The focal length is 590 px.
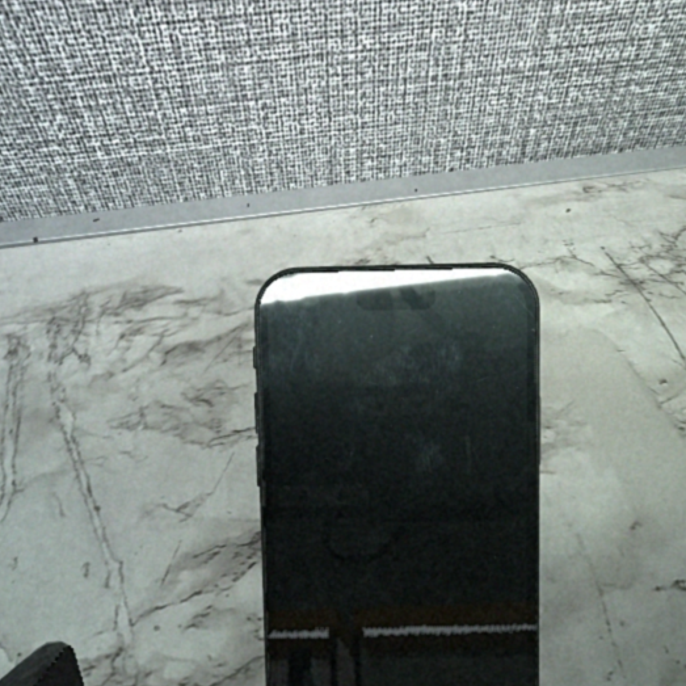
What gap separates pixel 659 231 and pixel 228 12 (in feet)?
1.042

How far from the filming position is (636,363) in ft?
1.093

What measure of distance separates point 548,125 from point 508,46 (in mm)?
79

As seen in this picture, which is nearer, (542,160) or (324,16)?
(324,16)

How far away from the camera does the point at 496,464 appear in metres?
0.151

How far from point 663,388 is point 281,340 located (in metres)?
0.257

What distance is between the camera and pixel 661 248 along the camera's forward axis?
1.281 ft

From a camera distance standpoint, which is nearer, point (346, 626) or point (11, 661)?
point (346, 626)

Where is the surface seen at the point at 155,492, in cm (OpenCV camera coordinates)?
(-9.2, 7.3, 28.9)

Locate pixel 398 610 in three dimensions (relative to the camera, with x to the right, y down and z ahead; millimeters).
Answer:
(14, 69, 155)

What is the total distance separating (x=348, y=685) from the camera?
6.21 inches

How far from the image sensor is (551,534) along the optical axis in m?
0.275

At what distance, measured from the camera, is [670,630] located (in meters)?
0.250

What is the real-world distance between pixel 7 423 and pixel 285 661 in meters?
0.232

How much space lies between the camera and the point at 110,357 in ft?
1.118

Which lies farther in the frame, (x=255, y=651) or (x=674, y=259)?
(x=674, y=259)

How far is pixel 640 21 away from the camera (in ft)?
1.343
